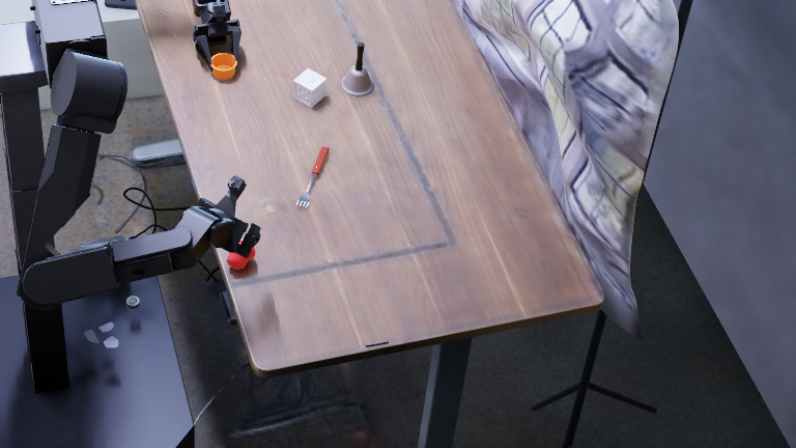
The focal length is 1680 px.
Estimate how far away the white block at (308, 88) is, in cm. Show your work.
Real span ≈ 7.4 cm
Endpoints: (301, 102), (317, 73)
Span in the image = sqrt((317 - 301)^2 + (102 - 73)^2) = 33 px
Depth = focal length * real span / span in the image = 1680 * 7.4 / 33 = 376.7 cm
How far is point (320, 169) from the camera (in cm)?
362.4
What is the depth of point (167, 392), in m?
3.964
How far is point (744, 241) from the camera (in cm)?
437.3
